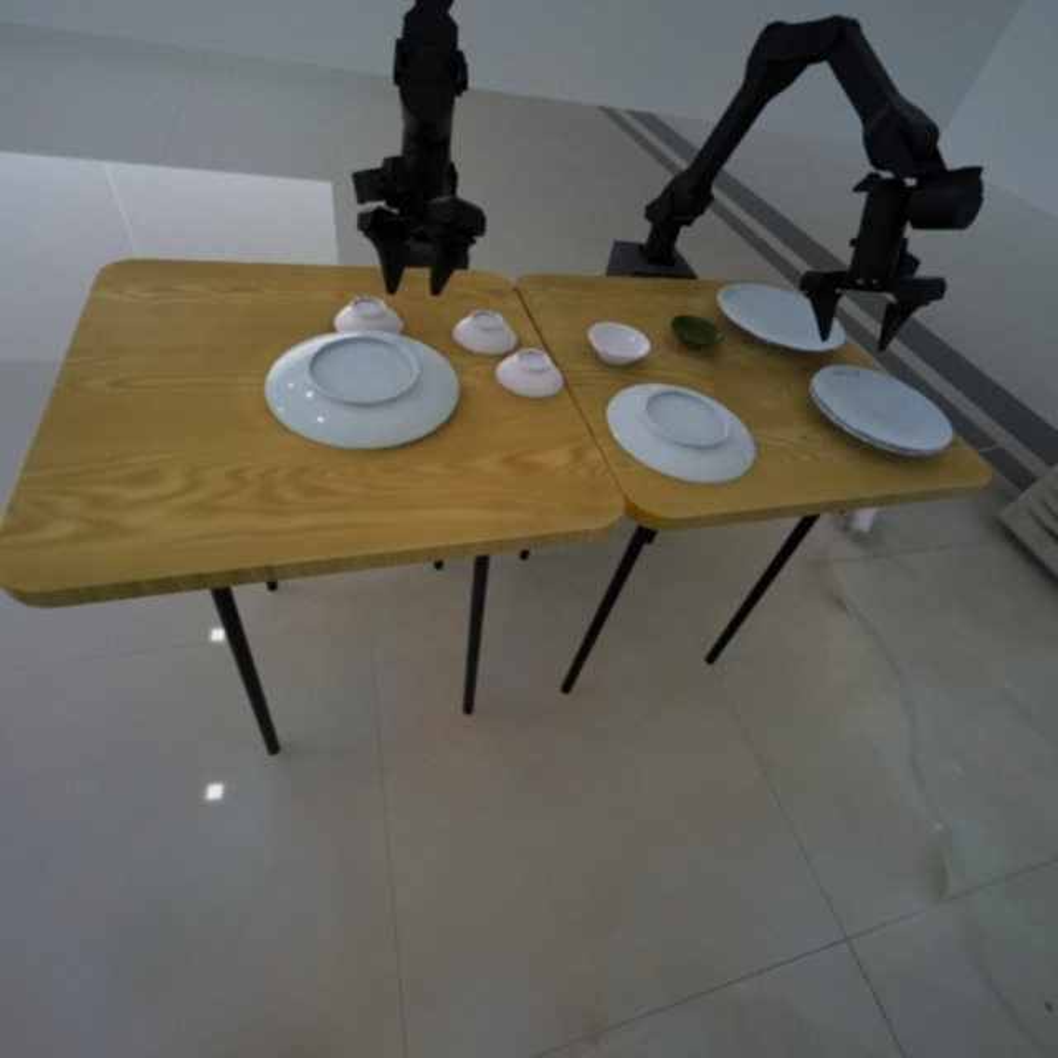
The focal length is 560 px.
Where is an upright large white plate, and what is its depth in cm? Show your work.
Position in the image: (751, 308)
Opposite edges: (717, 296), (844, 338)
Size in pixels = √((844 − 717)² + (338 − 296)²) = 134 px
Real size ≈ 23.0 cm
Depth = focal length × real size / size in pixels = 560 × 23.0 / 134 = 96.1 cm
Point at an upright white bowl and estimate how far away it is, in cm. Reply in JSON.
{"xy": [602, 338], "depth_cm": 85.7}
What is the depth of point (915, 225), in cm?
72.2
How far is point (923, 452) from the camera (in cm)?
78.1
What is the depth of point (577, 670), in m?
1.167
